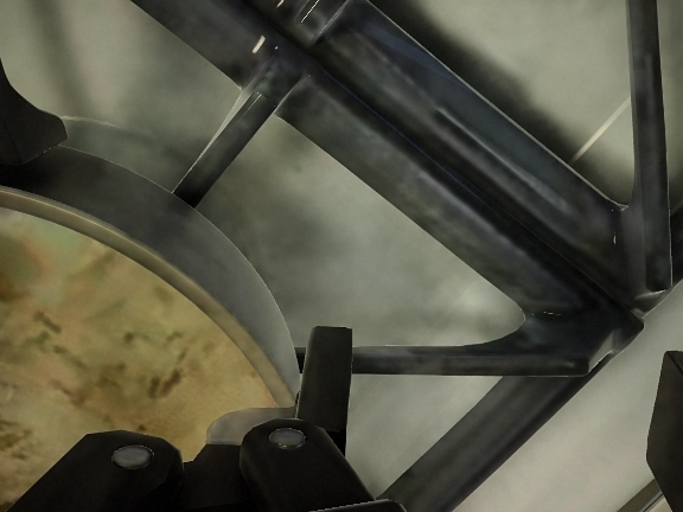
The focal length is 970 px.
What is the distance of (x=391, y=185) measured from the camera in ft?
0.901

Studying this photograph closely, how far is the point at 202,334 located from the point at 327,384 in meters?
0.133

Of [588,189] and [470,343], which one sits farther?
[470,343]

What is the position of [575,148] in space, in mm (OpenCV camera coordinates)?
(74, -34, 301)

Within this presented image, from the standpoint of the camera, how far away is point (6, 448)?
0.286 meters

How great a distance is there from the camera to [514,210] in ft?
0.903

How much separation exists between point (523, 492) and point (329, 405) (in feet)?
0.665

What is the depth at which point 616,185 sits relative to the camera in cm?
29.1

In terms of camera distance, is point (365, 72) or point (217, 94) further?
point (217, 94)

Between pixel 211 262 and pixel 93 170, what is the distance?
37mm

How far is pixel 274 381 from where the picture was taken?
0.212m

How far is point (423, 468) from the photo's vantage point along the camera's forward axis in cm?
31.6

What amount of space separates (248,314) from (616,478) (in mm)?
150

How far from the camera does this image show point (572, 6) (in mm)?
285

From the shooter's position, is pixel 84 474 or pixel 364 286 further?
pixel 364 286

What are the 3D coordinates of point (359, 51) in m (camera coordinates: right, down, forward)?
(0.005, -0.055, 0.259)

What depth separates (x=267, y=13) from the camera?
0.256 m
